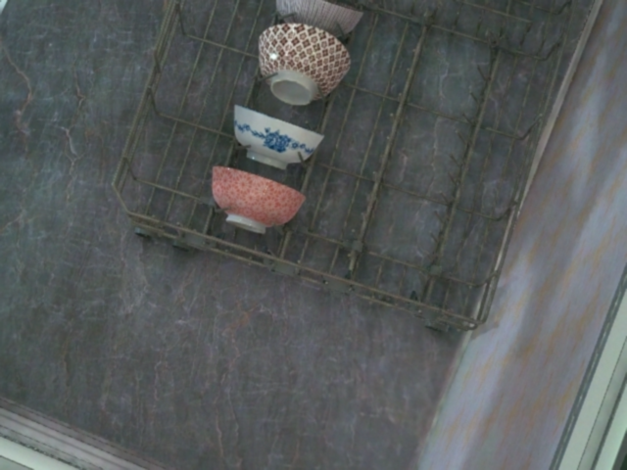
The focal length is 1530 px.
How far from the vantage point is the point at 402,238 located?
1.92 metres

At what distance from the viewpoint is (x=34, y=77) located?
193.3cm

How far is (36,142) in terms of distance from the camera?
1919mm

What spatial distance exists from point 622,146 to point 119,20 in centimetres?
78.7

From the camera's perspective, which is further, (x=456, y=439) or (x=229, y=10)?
(x=229, y=10)

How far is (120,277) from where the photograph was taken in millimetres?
1896

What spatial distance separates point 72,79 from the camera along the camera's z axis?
1935 millimetres

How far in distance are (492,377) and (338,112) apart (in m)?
0.48

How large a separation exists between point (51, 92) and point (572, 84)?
667mm

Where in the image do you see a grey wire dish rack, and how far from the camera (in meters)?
(152,229), 1.810 meters

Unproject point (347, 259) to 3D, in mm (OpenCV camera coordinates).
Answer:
(42, 31, 1914)

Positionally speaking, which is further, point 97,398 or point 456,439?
point 97,398

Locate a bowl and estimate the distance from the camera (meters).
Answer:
(312, 63), 1.821 meters

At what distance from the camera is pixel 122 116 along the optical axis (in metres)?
1.93

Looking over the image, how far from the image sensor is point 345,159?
1.94 meters

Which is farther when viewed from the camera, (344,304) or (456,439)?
(344,304)

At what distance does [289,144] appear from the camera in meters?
1.81

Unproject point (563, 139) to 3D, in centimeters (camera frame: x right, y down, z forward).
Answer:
(30.3, -11.5, 184.7)

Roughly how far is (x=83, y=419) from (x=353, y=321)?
0.35m
